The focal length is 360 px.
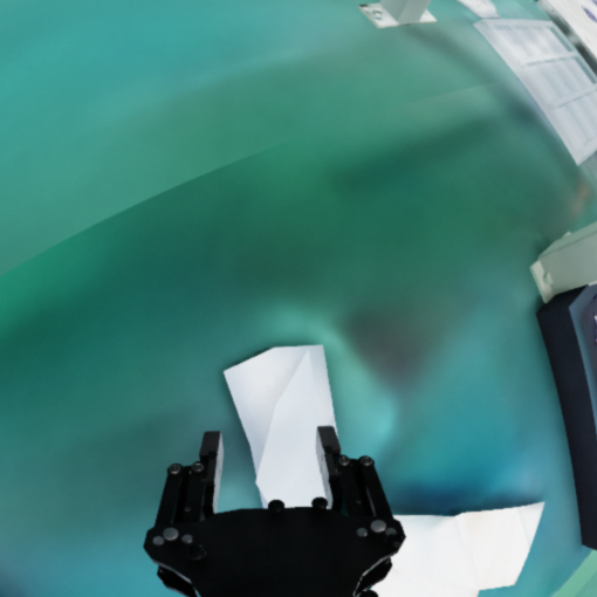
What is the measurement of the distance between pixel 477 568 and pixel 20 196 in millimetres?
449

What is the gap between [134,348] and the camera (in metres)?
0.199

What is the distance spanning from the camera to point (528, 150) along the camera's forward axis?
29.2 cm

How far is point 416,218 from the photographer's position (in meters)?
0.249

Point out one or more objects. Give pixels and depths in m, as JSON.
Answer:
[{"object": "grey metal post", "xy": [589, 252], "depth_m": 0.215}]

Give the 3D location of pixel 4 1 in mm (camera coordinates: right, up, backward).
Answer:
(-333, 337, -202)

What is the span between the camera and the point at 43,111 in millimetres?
203

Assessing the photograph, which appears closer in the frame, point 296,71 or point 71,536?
point 71,536

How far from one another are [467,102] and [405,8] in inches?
4.48

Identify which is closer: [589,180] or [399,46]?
[399,46]

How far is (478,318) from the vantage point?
0.817 feet

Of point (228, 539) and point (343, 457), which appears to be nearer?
point (228, 539)

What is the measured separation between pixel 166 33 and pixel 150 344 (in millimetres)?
259

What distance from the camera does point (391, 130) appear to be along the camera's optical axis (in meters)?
0.258

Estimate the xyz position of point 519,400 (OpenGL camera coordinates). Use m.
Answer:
(0.181, -0.086, -0.249)

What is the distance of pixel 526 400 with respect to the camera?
250 mm

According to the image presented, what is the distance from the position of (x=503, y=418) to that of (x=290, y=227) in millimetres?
222

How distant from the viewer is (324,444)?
15.8cm
